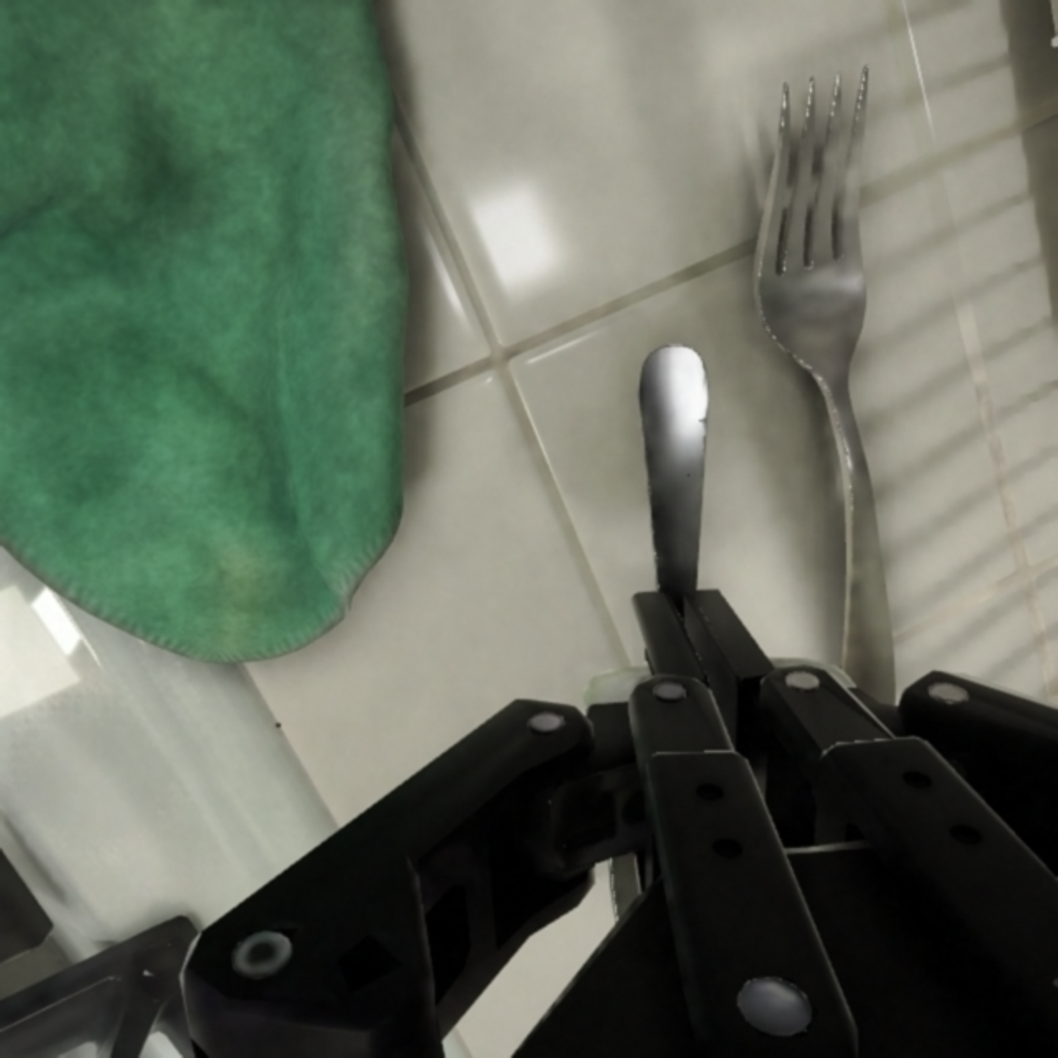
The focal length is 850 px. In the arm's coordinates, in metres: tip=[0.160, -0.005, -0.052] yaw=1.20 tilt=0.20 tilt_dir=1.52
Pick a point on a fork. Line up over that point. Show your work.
Fork: pixel (812, 309)
Spot straight below the gripper: (612, 577)
Gap right in the image ~ 0.049 m
Gap up in the image ~ 0.060 m
Image right, in the arm's axes = (cos(yaw), sin(yaw)) = (cos(1.20), sin(1.20)) = (0.362, 0.932)
Image up, in the arm's axes = (-sin(yaw), cos(yaw)) = (-0.932, 0.362)
Move = gap right * image right + gap up * image up = 0.049 * (0.362, 0.932) + 0.060 * (-0.932, 0.362) = (-0.038, 0.067) m
New position = tip + move = (0.160, -0.005) + (-0.038, 0.067) = (0.122, 0.062) m
Length of the move = sqrt((-0.038)**2 + 0.067**2) = 0.077 m
Already lined up (within 0.02 m)? 0.077 >= 0.02, so no
